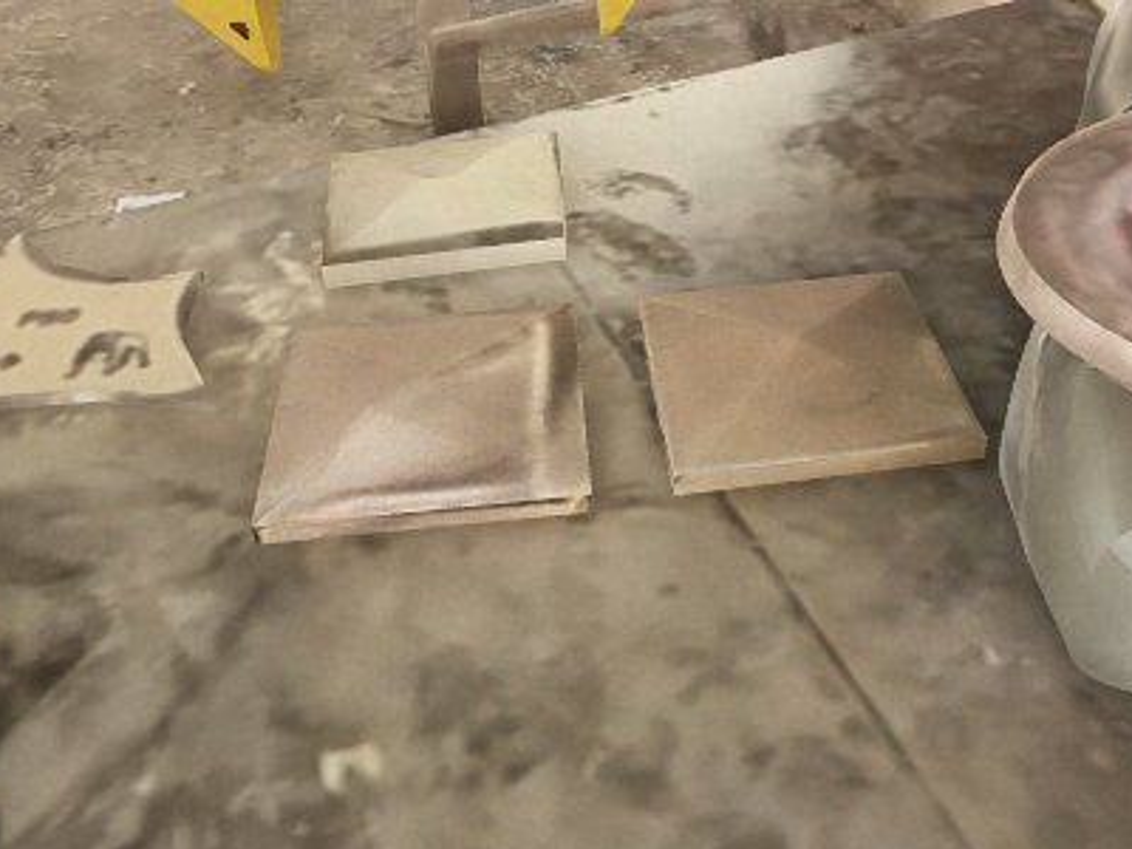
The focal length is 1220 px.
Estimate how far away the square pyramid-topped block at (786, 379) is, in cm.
29.1
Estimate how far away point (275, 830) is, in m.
0.215
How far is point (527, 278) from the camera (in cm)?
34.4
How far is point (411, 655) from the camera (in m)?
0.243
